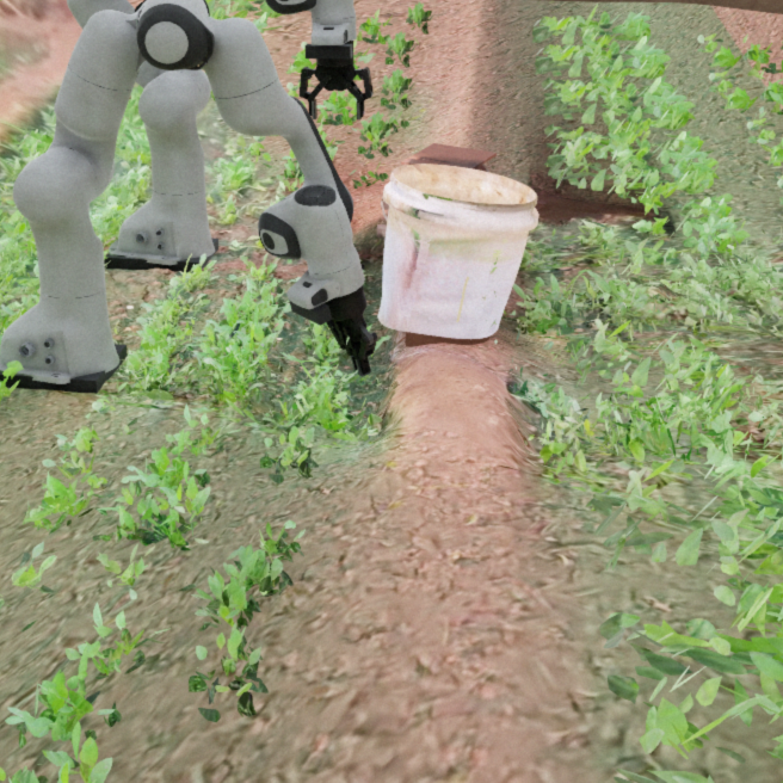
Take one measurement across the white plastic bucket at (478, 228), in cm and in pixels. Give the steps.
Real size: about 23.9 cm
Opposite edges: (384, 243), (521, 260)
Apparent size = sqrt((521 - 384)^2 + (260 - 243)^2) = 138 px
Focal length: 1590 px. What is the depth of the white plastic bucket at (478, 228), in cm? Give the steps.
Depth = focal length * real size / apparent size = 1590 * 23.9 / 138 = 275.4 cm
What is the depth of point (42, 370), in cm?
272.2
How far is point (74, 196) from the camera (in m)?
2.58
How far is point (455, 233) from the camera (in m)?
2.66
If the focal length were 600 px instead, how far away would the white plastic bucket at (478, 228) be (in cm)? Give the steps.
Depth = focal length * real size / apparent size = 600 * 23.9 / 138 = 103.9 cm
